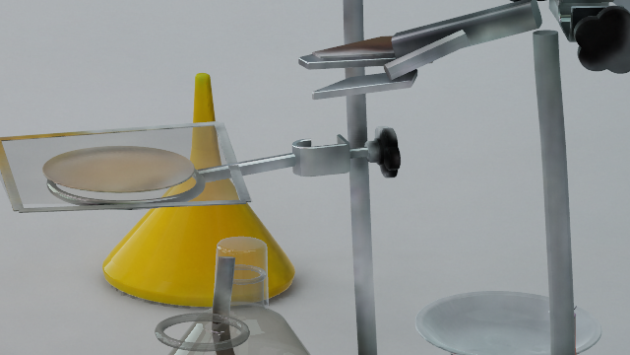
deeper object, the clear glass cylinder seen at column 242, row 248 vs the surface at column 158, row 237: The surface at column 158, row 237
deeper object, the surface at column 371, row 327 vs the surface at column 448, row 124: The surface at column 448, row 124
deeper object, the surface at column 327, row 169 vs the surface at column 422, row 211: The surface at column 422, row 211
deeper object, the wire gauze seen at column 19, row 165 vs the surface at column 462, row 248: The surface at column 462, row 248
deeper object, the surface at column 273, row 248 vs the weighing pan seen at column 496, row 341: The surface at column 273, row 248
Euclidean the surface at column 371, row 327–the weighing pan seen at column 496, row 341: 0.11 m
the wire gauze seen at column 19, row 165 ↔ the clear glass cylinder seen at column 242, row 248 distance: 0.13 m
